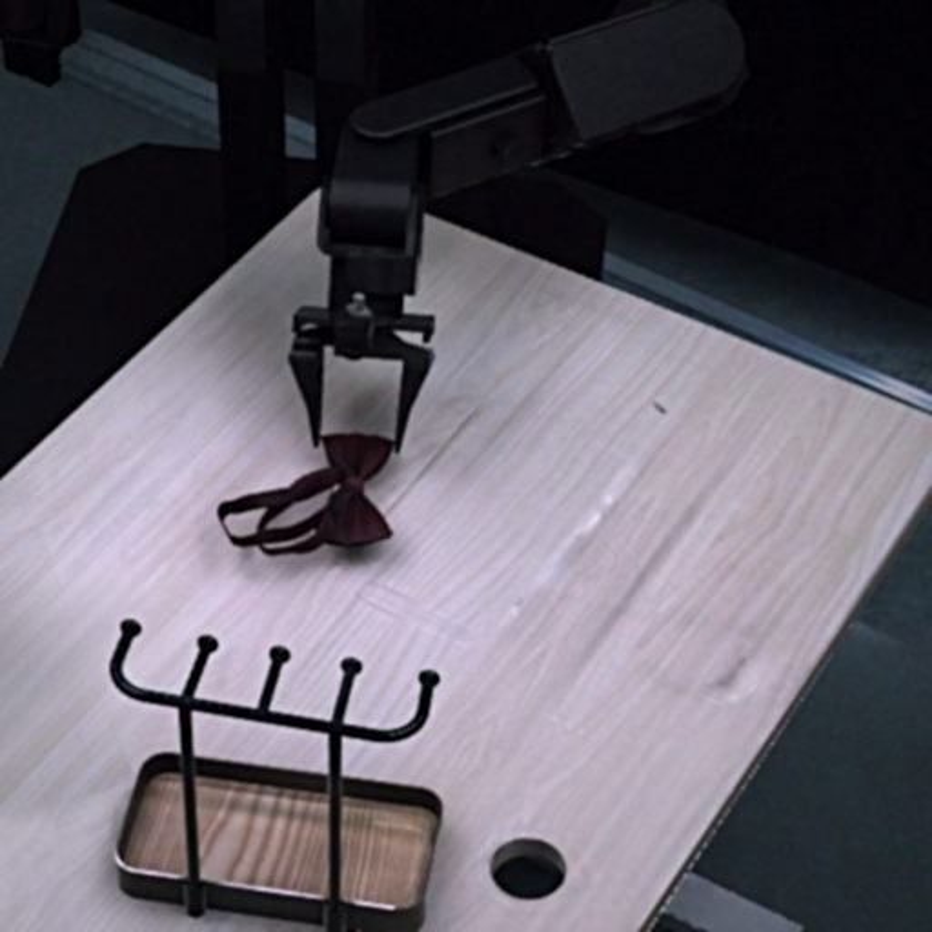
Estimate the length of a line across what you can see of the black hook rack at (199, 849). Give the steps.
Physical size: about 19.8 cm
Opposite edges: (140, 766), (438, 796)
Size in pixels = sqrt((438 - 140)^2 + (796 - 766)^2) = 300 px
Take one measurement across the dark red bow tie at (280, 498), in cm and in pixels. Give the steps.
Physical size: about 10.9 cm
Opposite edges: (216, 508), (363, 487)
Size in pixels = sqrt((363 - 216)^2 + (508 - 487)^2) = 148 px
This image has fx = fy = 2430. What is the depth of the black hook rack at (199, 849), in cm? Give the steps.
Depth = focal length * physical size / size in pixels = 2430 * 19.8 / 300 = 160.4 cm
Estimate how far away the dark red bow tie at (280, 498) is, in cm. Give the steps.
Depth = focal length * physical size / size in pixels = 2430 * 10.9 / 148 = 179.0 cm
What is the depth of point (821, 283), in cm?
305.5
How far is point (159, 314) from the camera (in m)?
2.586
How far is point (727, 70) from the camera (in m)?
1.880
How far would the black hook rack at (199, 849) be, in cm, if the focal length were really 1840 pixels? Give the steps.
Depth = focal length * physical size / size in pixels = 1840 * 19.8 / 300 = 121.4 cm
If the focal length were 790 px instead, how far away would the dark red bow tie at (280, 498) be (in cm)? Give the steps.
Depth = focal length * physical size / size in pixels = 790 * 10.9 / 148 = 58.2 cm
